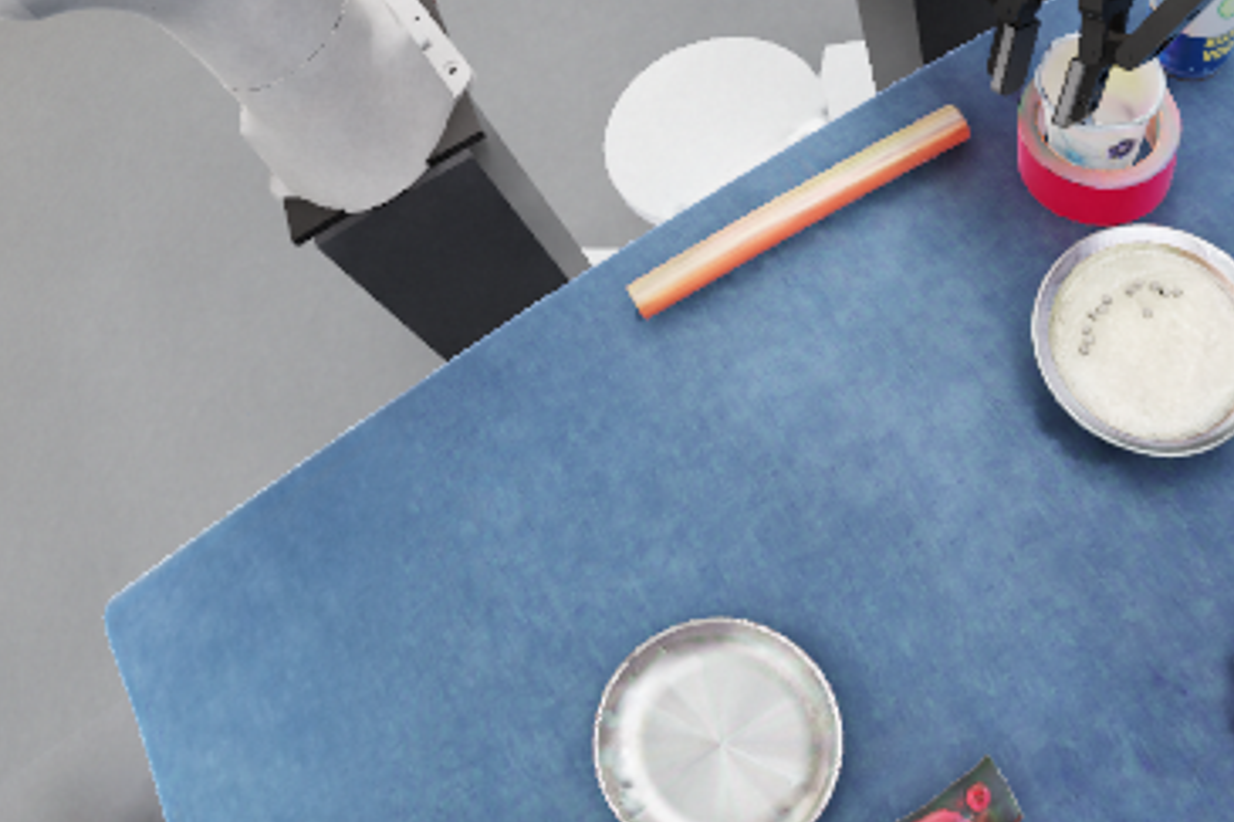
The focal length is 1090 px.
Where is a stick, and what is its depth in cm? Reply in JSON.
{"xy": [802, 211], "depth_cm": 66.4}
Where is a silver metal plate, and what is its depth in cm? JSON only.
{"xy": [738, 728], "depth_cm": 57.7}
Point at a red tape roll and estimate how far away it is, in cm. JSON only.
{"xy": [1090, 194], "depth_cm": 61.2}
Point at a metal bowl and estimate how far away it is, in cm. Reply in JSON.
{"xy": [1083, 262], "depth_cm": 59.2}
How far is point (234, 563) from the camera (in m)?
0.68
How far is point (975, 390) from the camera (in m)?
0.62
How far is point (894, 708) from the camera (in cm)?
56.5
